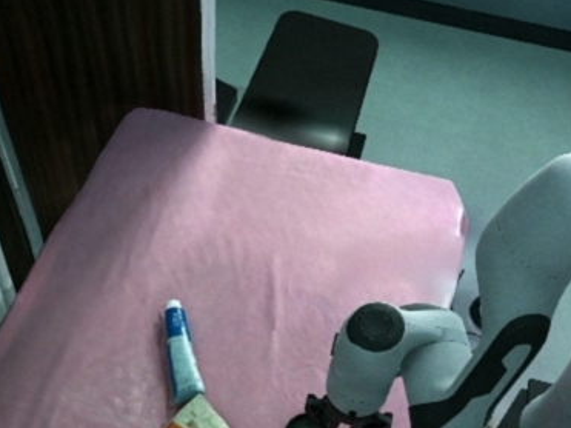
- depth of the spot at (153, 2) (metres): 1.79
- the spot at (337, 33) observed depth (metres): 2.40
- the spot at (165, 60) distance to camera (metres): 1.92
